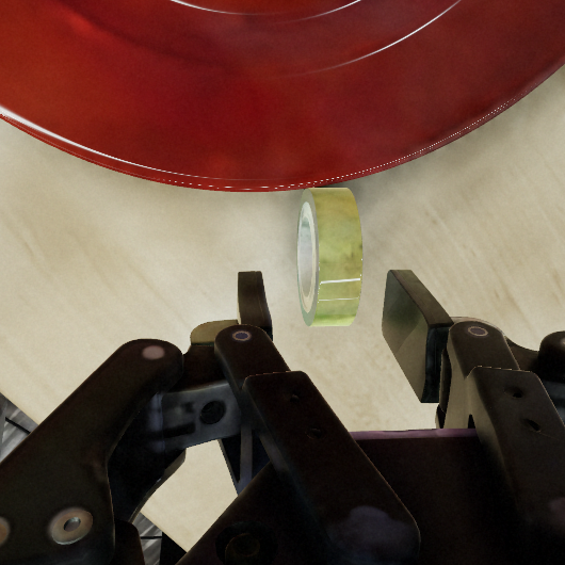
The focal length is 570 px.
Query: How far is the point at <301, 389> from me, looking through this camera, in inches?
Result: about 3.8 in
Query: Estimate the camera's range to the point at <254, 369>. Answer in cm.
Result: about 10.9 cm
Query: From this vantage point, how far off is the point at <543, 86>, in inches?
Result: about 7.7 in
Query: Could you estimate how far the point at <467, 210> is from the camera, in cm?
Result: about 21.3 cm
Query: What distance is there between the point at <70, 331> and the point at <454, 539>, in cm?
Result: about 17.1 cm
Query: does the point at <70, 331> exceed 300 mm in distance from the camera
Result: no
